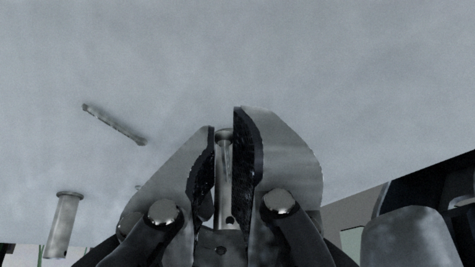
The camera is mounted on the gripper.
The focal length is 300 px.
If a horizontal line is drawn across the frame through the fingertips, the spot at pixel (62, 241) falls below it.
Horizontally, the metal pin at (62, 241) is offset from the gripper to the left.
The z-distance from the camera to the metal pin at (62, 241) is 30.1 centimetres.
